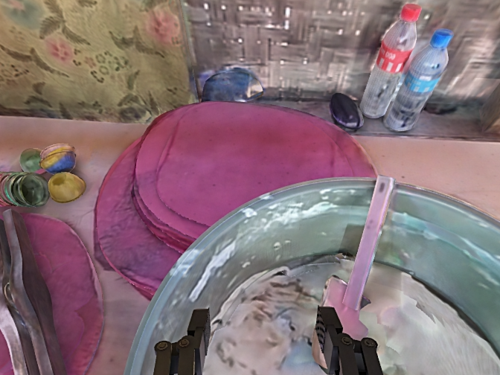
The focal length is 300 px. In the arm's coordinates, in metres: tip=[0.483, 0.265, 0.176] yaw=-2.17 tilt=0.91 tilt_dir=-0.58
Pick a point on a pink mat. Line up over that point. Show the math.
Pink mat: pixel (140, 260)
Spot straight below the gripper: (262, 359)
Gap right in the picture ≈ -0.188 m
Gap up in the picture ≈ 0.148 m
Picture right, in the arm's axes = (cos(yaw), sin(yaw)) = (cos(-2.17), sin(-2.17)) = (-0.564, -0.826)
Picture up, in the arm's axes = (-sin(yaw), cos(yaw)) = (0.826, -0.564)
Move = gap right × picture right + gap up × picture up = -0.188 × (-0.564, -0.826) + 0.148 × (0.826, -0.564) = (0.228, 0.072) m
Target = tip + move = (0.483, 0.265) + (0.228, 0.072) = (0.711, 0.337) m
Length of the move = √(0.228² + 0.072²) = 0.239 m
Lined up before the move (within 0.02 m)? 0.239 ≥ 0.02, so no
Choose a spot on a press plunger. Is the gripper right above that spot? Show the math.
Press plunger: pixel (50, 362)
Spot straight below the gripper: (262, 359)
Gap right in the picture ≈ -0.259 m
Gap up in the picture ≈ -0.002 m
Picture right, in the arm's axes = (cos(yaw), sin(yaw)) = (cos(-2.17), sin(-2.17)) = (-0.564, -0.826)
Picture up, in the arm's axes = (-sin(yaw), cos(yaw)) = (0.826, -0.564)
Move = gap right × picture right + gap up × picture up = -0.259 × (-0.564, -0.826) + (-0.002) × (0.826, -0.564) = (0.144, 0.215) m
Target = tip + move = (0.483, 0.265) + (0.144, 0.215) = (0.627, 0.480) m
Length of the move = √(0.144² + 0.215²) = 0.259 m
Lined up (within 0.02 m)? 0.259 ≥ 0.02, so no
